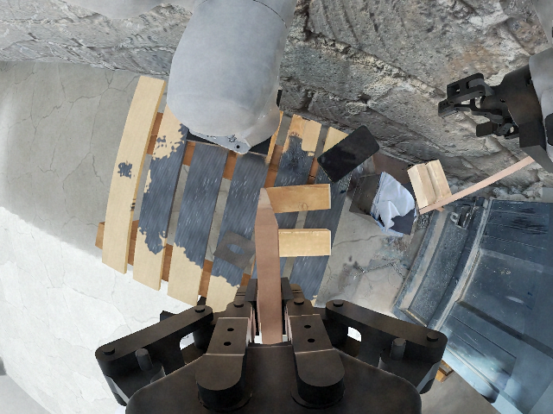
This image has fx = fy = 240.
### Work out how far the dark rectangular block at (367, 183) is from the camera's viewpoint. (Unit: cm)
91.1 centimetres.

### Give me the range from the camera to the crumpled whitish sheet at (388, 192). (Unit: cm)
80.0 centimetres.

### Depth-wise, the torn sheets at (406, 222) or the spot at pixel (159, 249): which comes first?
The spot at pixel (159, 249).

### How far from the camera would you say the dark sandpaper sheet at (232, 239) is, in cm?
59.8 centimetres.

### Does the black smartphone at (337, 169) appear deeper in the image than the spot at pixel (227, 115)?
Yes.

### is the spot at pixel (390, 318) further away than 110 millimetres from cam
No.

